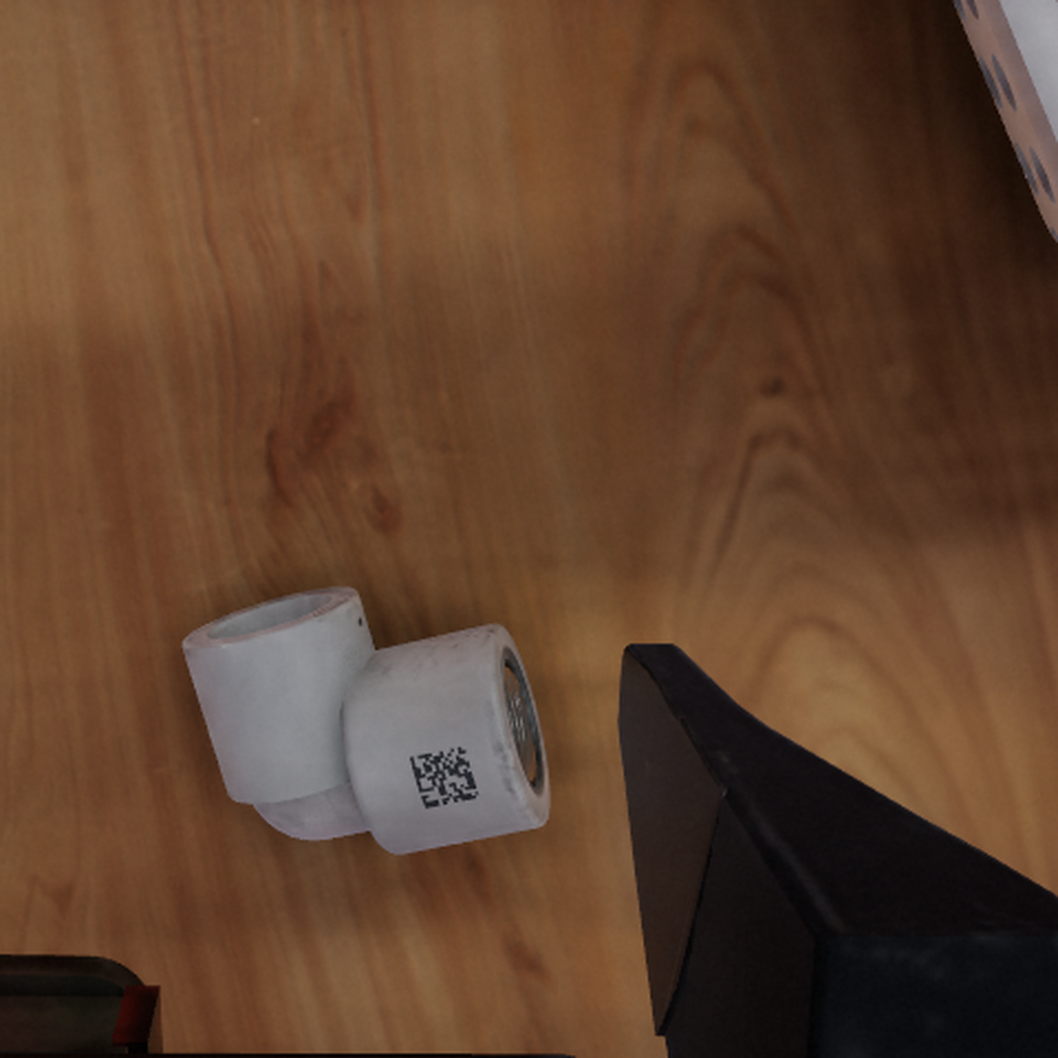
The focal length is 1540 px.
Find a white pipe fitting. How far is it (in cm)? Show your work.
Pixel: (303, 728)
Edge pixels: (214, 751), (530, 687)
Size in the image = sqrt((530 - 214)**2 + (751 - 687)**2) = 322 px
Physical size ~ 6.1 cm
Depth = focal length * physical size / size in the image = 1540 * 6.1 / 322 = 29.2 cm
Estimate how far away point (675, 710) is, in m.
0.177
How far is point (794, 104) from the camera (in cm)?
26.3
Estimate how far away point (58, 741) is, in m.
0.320
